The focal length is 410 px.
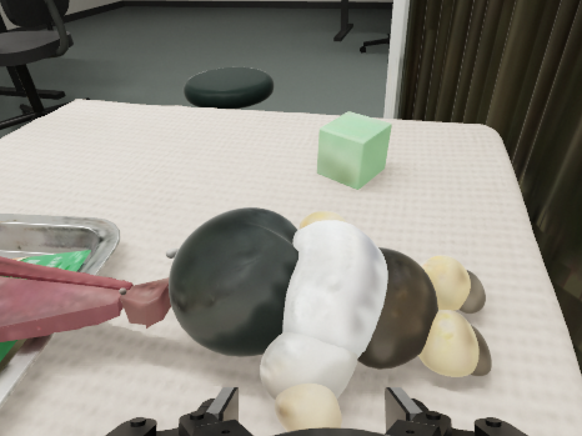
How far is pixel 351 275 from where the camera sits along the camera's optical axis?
212 mm

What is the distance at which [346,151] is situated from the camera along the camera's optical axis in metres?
0.379

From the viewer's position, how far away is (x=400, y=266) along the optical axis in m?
0.235

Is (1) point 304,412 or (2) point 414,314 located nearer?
(1) point 304,412

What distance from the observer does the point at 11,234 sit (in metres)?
0.339

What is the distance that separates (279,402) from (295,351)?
0.023 meters

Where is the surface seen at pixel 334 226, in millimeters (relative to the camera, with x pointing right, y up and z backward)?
(25, -5, -234)

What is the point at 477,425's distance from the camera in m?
0.136

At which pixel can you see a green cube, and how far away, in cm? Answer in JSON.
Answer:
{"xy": [342, 146], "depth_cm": 38.0}

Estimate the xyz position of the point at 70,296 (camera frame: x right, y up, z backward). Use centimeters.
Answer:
(-12.5, -4.5, -23.7)

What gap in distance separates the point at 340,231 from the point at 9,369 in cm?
19.4

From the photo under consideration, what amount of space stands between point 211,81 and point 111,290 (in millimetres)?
1208

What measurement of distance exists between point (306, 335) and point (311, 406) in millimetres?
33

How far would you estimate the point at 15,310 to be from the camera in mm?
234

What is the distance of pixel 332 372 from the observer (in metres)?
0.196

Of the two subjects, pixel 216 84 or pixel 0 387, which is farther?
pixel 216 84

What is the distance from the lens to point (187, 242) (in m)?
0.226

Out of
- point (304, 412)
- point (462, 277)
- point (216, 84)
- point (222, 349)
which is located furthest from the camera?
point (216, 84)
